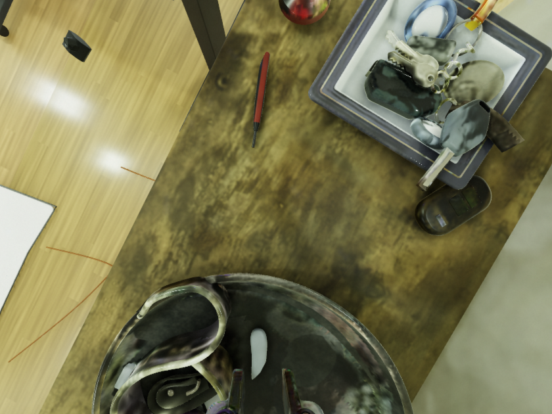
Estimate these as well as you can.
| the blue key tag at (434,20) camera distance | 19.4 centimeters |
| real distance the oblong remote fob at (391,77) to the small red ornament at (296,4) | 10.7 centimeters |
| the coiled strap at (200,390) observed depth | 19.1 centimeters |
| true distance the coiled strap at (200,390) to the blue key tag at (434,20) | 40.0 centimeters |
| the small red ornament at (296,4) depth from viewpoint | 18.8 centimeters |
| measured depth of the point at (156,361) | 16.3 centimeters |
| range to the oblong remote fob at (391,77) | 19.7 centimeters |
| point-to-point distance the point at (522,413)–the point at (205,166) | 32.2 centimeters |
